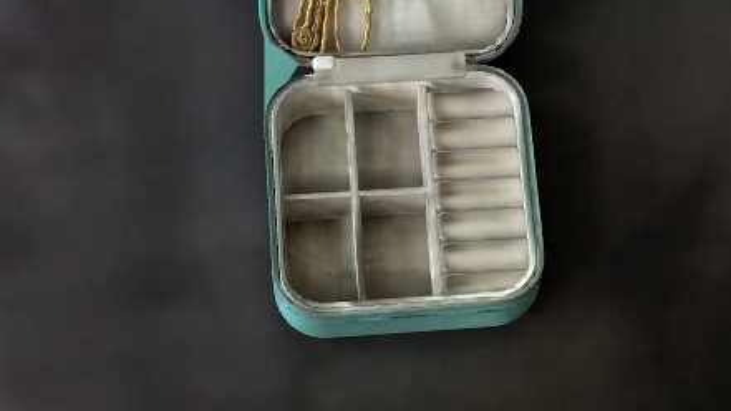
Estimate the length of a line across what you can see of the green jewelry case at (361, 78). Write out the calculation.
Real span ≈ 8.8 cm
Edge pixels: (265, 84), (505, 71)
Apparent span = √((505 − 265)² + (84 − 71)²) = 240 px
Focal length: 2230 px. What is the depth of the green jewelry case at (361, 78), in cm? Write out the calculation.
Depth = focal length × real span ÷ apparent span = 2230 × 8.8 ÷ 240 = 81.8 cm
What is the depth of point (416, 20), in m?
0.837
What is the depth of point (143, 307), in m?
0.811
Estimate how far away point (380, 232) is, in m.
0.824
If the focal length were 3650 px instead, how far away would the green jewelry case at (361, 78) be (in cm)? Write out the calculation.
Depth = focal length × real span ÷ apparent span = 3650 × 8.8 ÷ 240 = 133.8 cm
